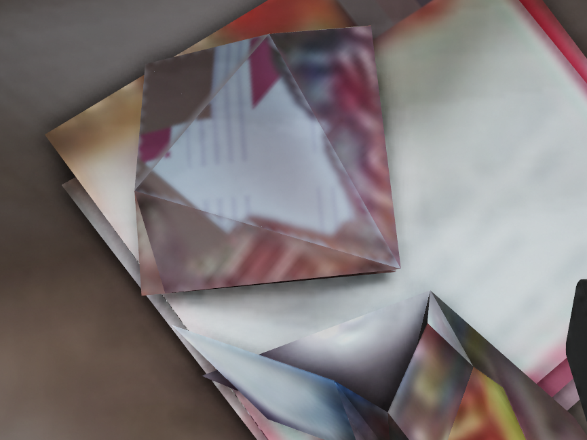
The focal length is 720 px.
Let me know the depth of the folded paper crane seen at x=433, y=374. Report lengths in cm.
Around 19.1 centimeters.
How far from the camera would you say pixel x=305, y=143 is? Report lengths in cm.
Roughly 20.0 centimeters from the viewpoint.
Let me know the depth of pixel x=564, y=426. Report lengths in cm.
20.4 centimeters from the camera.
